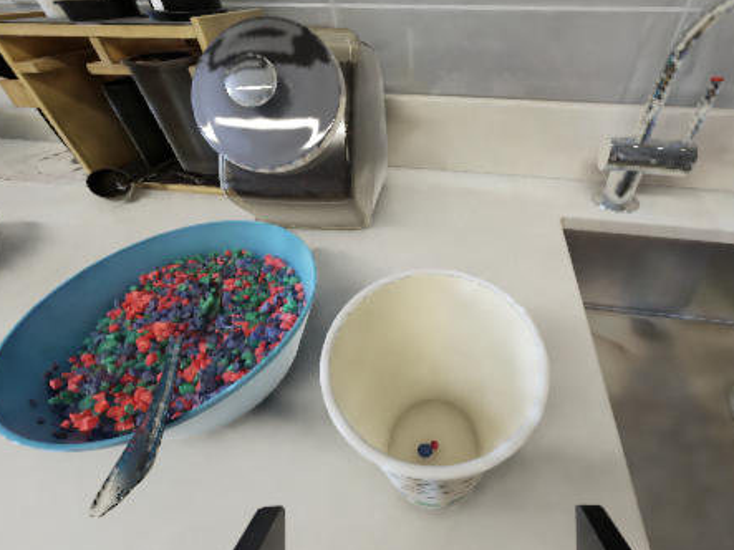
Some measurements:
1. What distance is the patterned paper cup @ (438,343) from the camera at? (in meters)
That's 0.189 m.
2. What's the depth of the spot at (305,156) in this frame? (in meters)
Roughly 0.274 m from the viewpoint.
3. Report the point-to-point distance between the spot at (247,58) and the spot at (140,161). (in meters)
I'd say 0.387 m.
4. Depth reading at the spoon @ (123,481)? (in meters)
Somewhere near 0.148 m.
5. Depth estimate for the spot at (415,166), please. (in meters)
Its depth is about 0.472 m.
